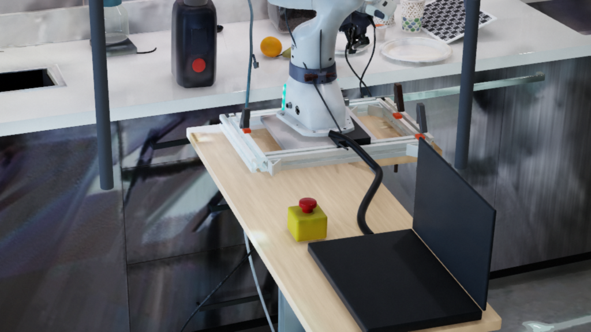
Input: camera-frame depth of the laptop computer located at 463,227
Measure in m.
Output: 2.40 m.
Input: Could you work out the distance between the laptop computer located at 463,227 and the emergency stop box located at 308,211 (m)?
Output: 0.38 m.
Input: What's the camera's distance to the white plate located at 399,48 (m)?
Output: 3.80 m.
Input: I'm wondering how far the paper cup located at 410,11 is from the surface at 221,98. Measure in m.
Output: 0.79 m.
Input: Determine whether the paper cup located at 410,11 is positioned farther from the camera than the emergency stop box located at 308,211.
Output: Yes.
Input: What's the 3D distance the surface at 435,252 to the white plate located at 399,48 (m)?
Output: 1.37 m.
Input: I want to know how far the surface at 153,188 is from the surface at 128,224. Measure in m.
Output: 0.13 m.
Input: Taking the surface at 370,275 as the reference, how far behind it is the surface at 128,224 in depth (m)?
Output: 1.05 m.
